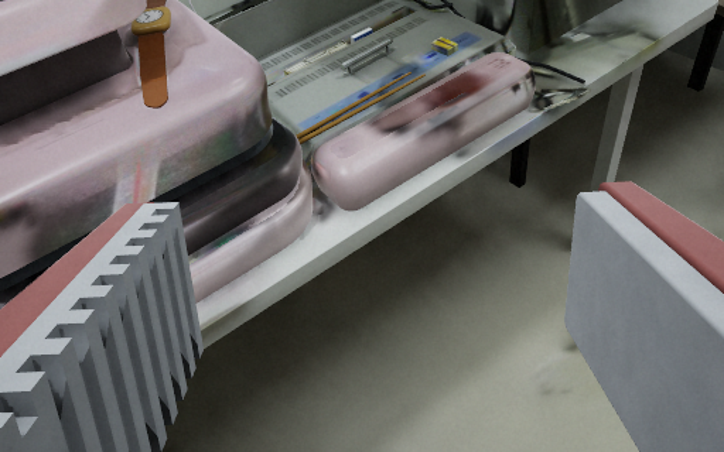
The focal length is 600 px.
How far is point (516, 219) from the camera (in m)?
1.633
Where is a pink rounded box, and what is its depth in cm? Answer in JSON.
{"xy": [400, 144], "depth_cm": 74.1}
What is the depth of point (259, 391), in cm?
136.0
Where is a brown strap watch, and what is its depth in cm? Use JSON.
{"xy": [160, 23], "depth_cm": 64.3}
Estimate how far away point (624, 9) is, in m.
1.010
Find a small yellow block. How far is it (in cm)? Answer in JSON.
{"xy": [441, 43], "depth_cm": 88.3}
